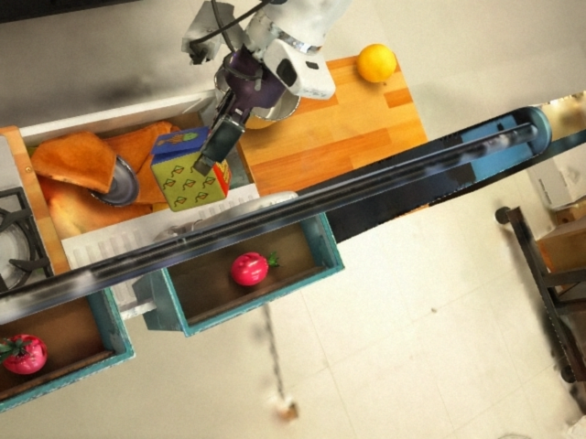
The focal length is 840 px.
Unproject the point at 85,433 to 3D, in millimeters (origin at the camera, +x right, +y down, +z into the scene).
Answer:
(-404, 418, 1634)

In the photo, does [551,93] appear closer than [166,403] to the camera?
No

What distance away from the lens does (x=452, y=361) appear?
2.227 m

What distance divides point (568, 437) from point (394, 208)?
1624 mm

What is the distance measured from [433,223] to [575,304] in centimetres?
45.4

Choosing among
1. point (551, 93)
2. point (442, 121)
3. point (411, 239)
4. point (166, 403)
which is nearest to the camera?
point (166, 403)

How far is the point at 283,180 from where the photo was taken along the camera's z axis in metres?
1.321

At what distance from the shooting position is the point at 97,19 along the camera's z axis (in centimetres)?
186.3

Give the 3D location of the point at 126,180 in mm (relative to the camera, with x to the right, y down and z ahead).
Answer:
(-241, -57, 1219)

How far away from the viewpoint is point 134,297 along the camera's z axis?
1.133 m

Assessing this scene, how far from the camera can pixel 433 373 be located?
2.179 metres

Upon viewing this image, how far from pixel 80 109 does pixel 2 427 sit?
66.9 cm

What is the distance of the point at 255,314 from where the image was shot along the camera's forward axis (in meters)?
1.915

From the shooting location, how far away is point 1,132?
108.5cm

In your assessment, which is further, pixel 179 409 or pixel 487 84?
pixel 487 84

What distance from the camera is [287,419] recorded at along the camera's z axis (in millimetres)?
1898

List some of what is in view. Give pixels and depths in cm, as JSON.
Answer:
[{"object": "plush cube", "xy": [184, 151], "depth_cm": 105.5}, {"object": "red radish", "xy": [33, 349], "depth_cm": 87.8}, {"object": "yellow fruit", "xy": [374, 57], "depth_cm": 143.0}]

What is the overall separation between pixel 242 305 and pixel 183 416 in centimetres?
78.7
